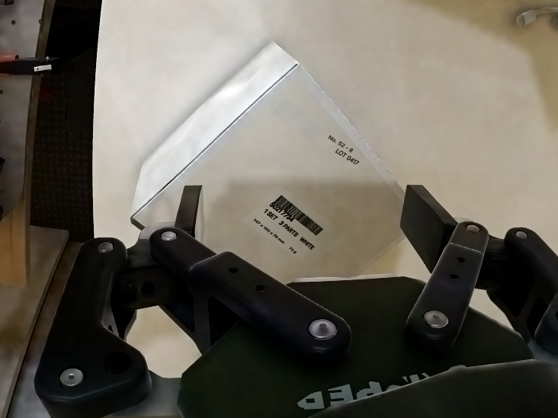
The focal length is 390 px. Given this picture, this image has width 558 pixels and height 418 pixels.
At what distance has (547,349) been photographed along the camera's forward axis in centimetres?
8.1

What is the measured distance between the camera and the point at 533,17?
0.260m

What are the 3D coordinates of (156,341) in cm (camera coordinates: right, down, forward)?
(-13.1, 14.7, 39.8)

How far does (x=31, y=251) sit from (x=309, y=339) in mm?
1409

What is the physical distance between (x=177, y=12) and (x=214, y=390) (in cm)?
24.1

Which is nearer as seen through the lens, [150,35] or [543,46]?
[150,35]

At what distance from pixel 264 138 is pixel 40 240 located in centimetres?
134.8

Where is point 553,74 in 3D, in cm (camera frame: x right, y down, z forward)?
(27.9, -12.9, 31.1)

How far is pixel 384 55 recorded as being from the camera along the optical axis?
0.906 feet

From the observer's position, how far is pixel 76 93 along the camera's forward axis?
99.2 cm

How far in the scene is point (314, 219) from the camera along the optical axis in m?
0.245

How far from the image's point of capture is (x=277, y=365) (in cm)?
7.5

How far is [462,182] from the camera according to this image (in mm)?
357

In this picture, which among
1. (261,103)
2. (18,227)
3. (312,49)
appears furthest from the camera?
(18,227)

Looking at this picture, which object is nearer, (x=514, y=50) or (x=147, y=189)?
(x=147, y=189)

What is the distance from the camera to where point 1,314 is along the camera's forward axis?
92.4 centimetres

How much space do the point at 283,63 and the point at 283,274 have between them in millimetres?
138
